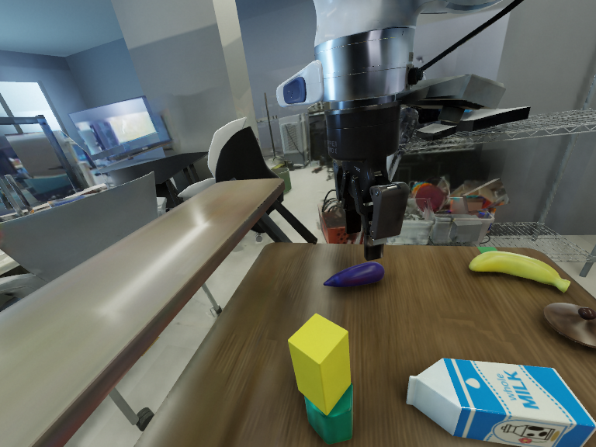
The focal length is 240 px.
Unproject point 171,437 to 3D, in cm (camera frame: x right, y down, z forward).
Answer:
(-11.2, 18.9, 21.0)

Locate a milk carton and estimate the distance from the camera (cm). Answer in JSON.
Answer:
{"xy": [527, 409], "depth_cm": 17.1}

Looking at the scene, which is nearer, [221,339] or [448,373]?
[448,373]

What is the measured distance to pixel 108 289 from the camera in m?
0.191

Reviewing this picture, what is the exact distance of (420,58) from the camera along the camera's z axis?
1.272 metres

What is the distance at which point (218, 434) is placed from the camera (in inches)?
8.21

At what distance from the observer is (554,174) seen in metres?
1.402

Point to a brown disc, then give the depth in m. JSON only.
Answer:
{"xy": [568, 320], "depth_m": 0.251}

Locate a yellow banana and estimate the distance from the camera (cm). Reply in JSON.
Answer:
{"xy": [490, 258], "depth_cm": 33.6}

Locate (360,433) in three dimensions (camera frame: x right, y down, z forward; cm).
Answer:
(5.0, 17.2, 20.0)

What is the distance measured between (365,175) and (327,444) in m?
0.236

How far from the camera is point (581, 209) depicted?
145.6 cm

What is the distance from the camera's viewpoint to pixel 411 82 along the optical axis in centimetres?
21.4

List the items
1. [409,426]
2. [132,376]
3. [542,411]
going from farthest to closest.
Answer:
[132,376] > [409,426] > [542,411]

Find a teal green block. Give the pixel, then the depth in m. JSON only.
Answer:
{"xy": [343, 421], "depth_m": 0.183}

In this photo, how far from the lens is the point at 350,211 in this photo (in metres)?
0.339

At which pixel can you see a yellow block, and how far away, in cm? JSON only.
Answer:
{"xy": [320, 358], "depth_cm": 15.4}

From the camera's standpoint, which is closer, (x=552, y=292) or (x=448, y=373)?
(x=448, y=373)

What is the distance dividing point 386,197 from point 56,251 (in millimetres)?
821

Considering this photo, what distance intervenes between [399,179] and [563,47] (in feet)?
2.920

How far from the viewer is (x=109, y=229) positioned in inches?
28.24

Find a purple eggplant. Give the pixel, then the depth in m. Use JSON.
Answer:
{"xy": [350, 276], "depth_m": 0.340}

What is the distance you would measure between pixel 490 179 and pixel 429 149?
40.3 centimetres
